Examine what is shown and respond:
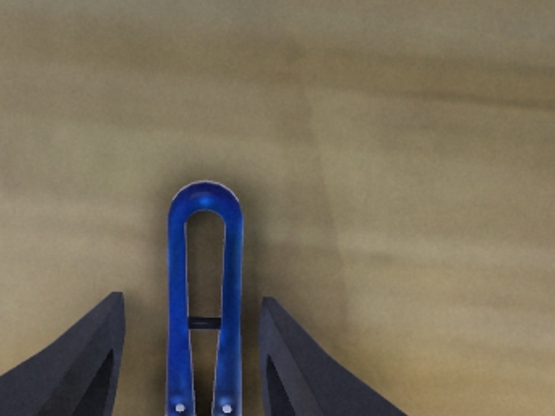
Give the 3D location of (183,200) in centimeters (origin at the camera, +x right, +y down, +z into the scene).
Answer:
(-2.5, -0.2, 10.4)

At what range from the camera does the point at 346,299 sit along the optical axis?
12.8 cm

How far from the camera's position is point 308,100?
0.11 metres

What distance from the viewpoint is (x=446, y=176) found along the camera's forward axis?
12.4cm

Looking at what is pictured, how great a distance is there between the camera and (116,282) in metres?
0.12

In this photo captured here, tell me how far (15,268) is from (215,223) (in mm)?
60

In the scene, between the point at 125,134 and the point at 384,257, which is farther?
the point at 384,257

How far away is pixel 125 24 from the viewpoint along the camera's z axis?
0.329 feet

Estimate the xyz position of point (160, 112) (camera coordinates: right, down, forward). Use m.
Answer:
(-0.031, -0.025, 0.107)

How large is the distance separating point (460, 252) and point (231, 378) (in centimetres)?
7.4

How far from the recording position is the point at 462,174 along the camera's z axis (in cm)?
12.5

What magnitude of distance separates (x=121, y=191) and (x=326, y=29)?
6.8 cm

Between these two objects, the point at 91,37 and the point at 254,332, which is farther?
the point at 254,332

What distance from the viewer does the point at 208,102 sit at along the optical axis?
4.27 inches

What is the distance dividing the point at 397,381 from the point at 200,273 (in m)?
0.07

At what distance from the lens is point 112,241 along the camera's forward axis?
0.370 ft

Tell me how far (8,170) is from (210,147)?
56mm

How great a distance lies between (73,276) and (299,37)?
90 mm

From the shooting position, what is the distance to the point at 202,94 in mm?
108

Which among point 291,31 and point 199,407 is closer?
point 291,31

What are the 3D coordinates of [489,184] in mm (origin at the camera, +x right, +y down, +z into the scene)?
(55, -6, 127)
